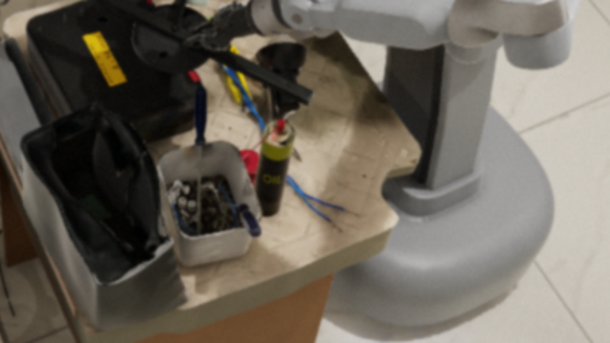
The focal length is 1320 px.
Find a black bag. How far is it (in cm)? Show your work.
Pixel: (92, 151)
Edges: (59, 118), (149, 319)
Apparent span = √((149 - 59)² + (319 - 118)²) = 220 px
Physical span ≈ 36.5 cm
Depth = focal length · physical span / apparent span = 1320 · 36.5 / 220 = 219.0 cm
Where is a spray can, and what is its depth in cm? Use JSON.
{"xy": [283, 131], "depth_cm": 215.5}
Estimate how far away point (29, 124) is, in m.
2.375
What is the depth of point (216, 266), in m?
2.242
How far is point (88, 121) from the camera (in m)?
2.192
